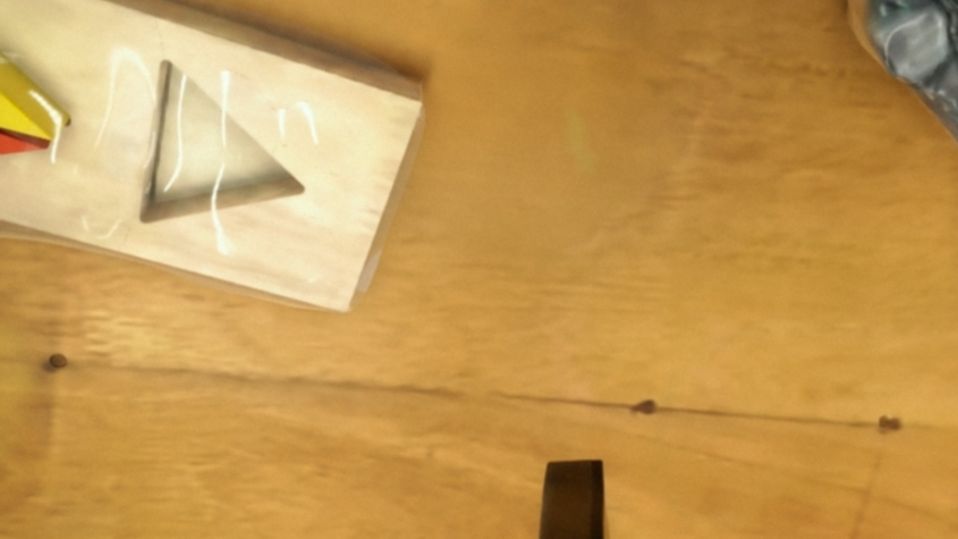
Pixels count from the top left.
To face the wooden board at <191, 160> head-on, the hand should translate 4.4 inches to the left and 1.1 inches up.
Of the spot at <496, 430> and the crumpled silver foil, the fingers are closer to the crumpled silver foil.
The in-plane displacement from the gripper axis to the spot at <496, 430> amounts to 2.1 inches to the left and 1.9 inches down.
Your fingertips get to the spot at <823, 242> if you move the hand 1.1 inches to the right, 0.0 inches up and 5.9 inches forward.
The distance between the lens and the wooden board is 10.4 inches.
